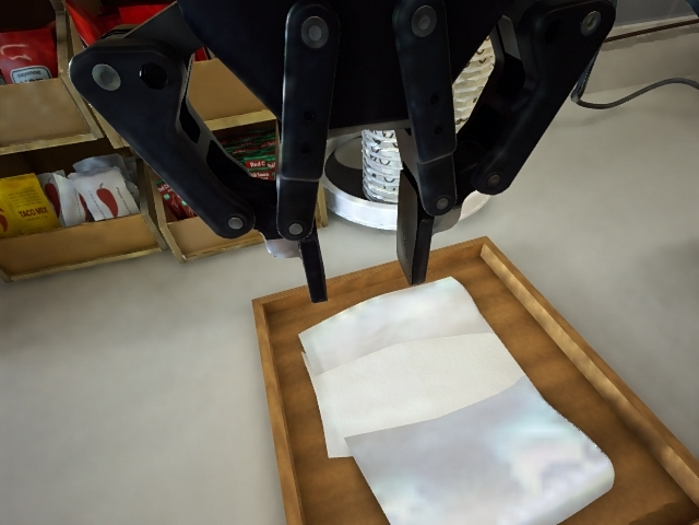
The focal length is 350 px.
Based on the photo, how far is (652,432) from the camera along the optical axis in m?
0.216

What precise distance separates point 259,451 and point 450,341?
0.527 feet

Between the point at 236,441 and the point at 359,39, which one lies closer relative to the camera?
the point at 359,39

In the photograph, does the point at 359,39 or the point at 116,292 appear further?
the point at 116,292

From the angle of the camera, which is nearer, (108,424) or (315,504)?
(315,504)

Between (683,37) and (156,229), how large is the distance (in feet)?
2.917

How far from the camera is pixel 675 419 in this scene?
0.241 metres

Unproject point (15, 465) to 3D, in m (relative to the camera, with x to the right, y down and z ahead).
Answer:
(-0.230, 0.140, 0.244)

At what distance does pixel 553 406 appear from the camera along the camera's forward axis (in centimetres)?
24.4

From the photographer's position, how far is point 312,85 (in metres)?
0.086

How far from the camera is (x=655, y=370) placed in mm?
266

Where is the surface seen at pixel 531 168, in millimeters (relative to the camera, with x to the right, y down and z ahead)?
(243, -125, 472)

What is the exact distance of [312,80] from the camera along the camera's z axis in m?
0.085

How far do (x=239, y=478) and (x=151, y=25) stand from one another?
0.247 m

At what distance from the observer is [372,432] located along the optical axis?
23.5 centimetres

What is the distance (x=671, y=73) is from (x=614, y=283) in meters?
0.608

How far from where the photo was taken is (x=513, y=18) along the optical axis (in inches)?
3.80
